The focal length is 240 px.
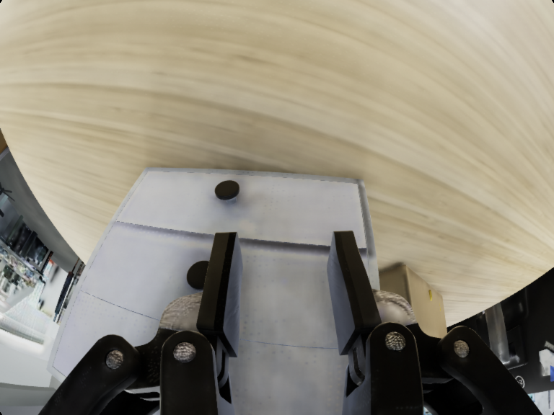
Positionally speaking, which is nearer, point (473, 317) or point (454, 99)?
point (454, 99)

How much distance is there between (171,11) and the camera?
0.083 m

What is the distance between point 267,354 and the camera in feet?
0.272

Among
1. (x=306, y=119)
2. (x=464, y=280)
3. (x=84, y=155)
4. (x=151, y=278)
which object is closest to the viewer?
(x=151, y=278)

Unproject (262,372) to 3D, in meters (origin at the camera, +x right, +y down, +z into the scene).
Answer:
(-0.006, 0.065, 0.078)

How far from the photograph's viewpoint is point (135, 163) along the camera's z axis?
165 mm

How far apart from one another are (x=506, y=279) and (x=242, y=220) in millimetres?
425

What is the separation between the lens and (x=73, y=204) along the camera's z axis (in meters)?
0.230

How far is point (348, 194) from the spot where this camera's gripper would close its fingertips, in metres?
0.072

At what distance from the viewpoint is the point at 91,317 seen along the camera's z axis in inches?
3.43

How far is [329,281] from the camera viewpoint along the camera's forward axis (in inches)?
3.36

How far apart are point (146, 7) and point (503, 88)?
0.675ft

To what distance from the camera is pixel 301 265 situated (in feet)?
0.364

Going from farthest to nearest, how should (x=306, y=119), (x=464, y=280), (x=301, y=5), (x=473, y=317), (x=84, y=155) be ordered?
(x=473, y=317)
(x=464, y=280)
(x=84, y=155)
(x=306, y=119)
(x=301, y=5)

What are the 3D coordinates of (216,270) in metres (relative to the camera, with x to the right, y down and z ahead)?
(-0.018, 0.018, 0.066)

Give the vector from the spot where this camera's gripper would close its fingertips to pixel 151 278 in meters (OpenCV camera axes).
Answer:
(-0.067, 0.020, 0.018)

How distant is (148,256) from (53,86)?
16.3cm

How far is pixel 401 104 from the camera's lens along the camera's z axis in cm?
10.9

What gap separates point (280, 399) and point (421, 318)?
0.197 metres

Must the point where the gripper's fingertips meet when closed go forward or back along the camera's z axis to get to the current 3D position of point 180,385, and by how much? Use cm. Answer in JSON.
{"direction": "back", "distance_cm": 5.2}

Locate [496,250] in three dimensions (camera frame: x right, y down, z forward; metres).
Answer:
(0.261, 0.051, 0.193)

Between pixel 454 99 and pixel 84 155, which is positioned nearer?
pixel 454 99

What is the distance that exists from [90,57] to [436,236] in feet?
1.022

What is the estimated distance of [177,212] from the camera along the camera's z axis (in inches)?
5.32

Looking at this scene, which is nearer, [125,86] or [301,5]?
[301,5]

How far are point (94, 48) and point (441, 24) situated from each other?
19.6cm

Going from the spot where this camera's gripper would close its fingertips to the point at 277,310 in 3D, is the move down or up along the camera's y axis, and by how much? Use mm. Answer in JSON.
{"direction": "down", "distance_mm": 28}
